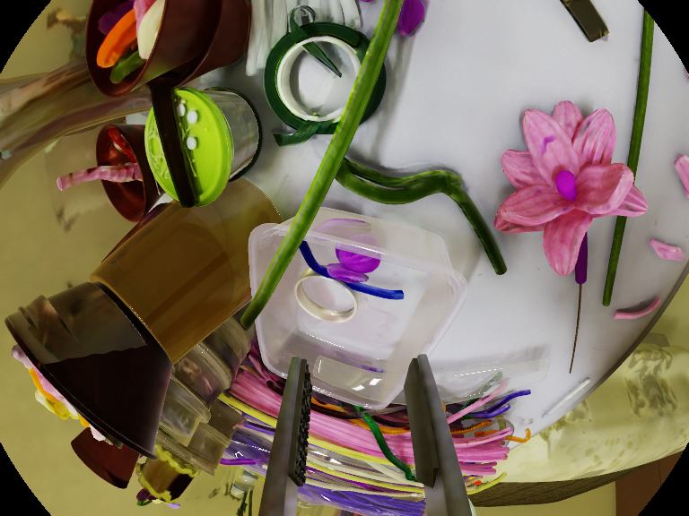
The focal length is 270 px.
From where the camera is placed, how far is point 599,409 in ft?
1.579

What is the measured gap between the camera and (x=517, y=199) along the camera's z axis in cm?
10.9

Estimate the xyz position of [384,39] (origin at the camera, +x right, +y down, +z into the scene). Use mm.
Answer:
(17, -92, 86)

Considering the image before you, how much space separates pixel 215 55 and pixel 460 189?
15.0 cm

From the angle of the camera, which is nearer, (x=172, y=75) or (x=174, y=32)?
(x=174, y=32)

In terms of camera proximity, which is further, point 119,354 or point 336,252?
point 336,252

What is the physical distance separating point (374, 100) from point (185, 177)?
0.109m

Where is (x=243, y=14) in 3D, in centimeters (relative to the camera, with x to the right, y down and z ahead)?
(-5.5, -13.3, 9.7)

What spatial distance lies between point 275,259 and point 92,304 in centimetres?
9.5

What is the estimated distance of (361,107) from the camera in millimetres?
99

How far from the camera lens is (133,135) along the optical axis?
0.401 ft

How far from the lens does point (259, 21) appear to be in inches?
3.96

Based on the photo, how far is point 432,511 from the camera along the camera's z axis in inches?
2.39

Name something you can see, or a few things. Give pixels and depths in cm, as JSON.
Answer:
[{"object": "green floral tape roll", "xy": [312, 124], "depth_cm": 13.4}, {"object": "pink flower", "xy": [570, 163], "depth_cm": 9.5}, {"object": "long green stem", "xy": [365, 75], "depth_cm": 9.3}, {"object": "dark tapered container", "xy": [81, 333], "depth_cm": 6.9}]

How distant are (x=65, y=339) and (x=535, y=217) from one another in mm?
206

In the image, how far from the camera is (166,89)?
9.9 centimetres

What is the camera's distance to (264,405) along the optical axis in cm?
22.9

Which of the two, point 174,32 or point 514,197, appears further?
point 514,197
